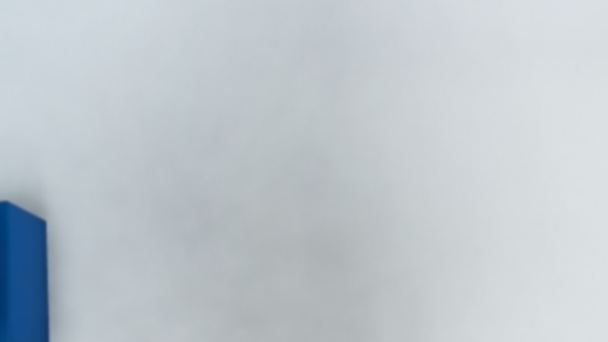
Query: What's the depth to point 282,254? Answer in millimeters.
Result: Approx. 148 mm.
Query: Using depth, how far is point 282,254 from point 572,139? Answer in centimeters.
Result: Approx. 7.6 cm.
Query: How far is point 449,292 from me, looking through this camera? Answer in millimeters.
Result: Approx. 145 mm.
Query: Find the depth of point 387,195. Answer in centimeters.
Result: Approx. 15.2 cm.
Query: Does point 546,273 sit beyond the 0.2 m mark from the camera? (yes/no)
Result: No.
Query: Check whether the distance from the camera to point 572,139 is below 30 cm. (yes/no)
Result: Yes.
